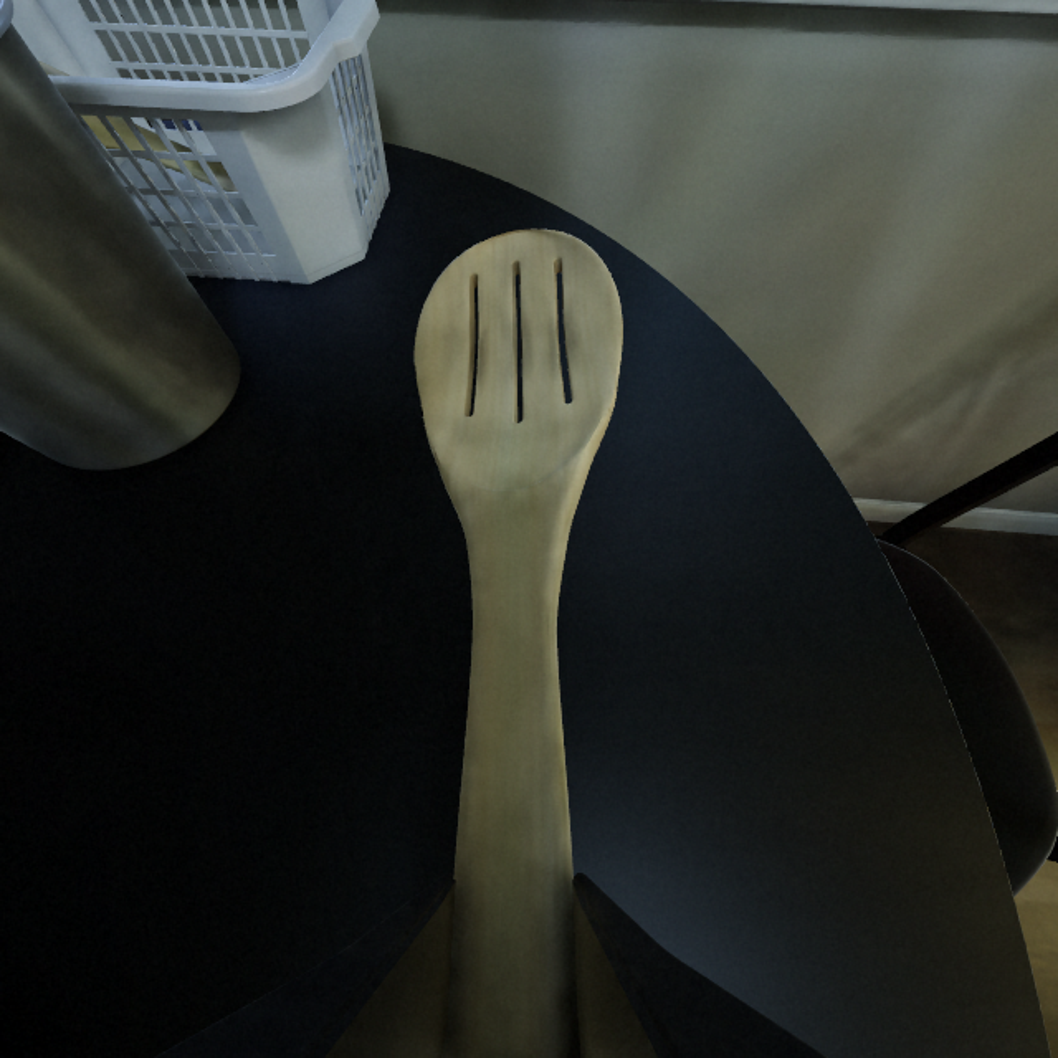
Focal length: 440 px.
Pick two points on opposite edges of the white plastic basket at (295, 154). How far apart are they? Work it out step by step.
Physical span ≈ 19.1 cm
Edge pixels: (200, 26), (200, 277)
Span in the image = 277 − 26 = 251 px
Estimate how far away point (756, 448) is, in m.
0.268
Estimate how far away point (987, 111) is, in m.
0.412
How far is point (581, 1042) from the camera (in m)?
0.063
